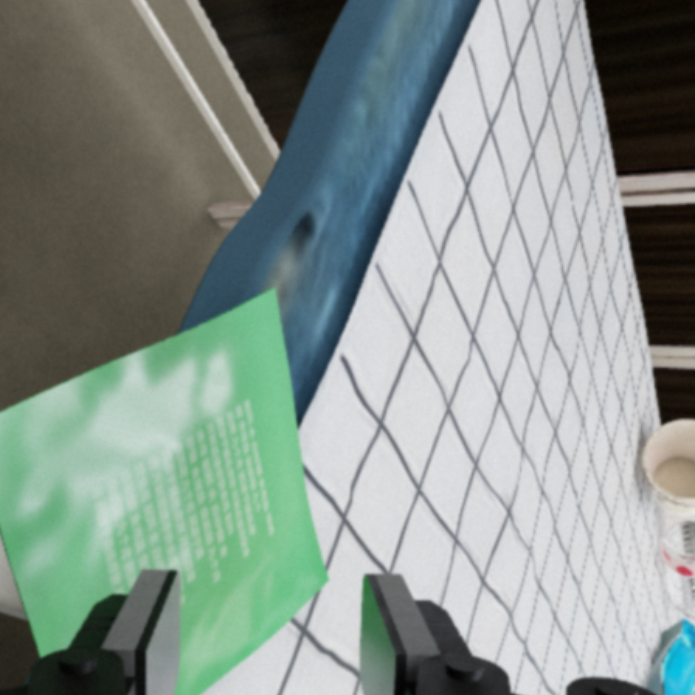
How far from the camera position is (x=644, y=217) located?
3.655 feet

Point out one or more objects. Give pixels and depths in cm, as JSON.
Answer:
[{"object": "clear plastic water bottle", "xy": [694, 540], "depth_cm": 79.7}]

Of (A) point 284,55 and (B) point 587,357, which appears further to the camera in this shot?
(A) point 284,55

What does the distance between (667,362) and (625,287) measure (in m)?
0.936

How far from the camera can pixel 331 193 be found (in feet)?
0.845

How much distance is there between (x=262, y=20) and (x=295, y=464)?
0.907 metres

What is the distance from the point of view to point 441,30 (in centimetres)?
32.7

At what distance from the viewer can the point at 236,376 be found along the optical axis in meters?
0.203

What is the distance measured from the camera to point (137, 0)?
104.7cm

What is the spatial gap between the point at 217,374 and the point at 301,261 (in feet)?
0.193

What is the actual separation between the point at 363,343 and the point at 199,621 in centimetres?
11.0

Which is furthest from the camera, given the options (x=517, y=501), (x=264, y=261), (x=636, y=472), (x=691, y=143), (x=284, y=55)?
(x=284, y=55)

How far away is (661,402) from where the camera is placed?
1.522 meters

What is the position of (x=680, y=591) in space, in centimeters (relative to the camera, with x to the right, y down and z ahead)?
(35.2, 26.0, 88.1)

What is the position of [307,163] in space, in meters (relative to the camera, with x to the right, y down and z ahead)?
(-0.013, -0.058, 0.264)

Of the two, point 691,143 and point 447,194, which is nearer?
point 447,194

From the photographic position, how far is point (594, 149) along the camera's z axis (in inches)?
20.56

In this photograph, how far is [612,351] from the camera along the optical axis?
0.601 m
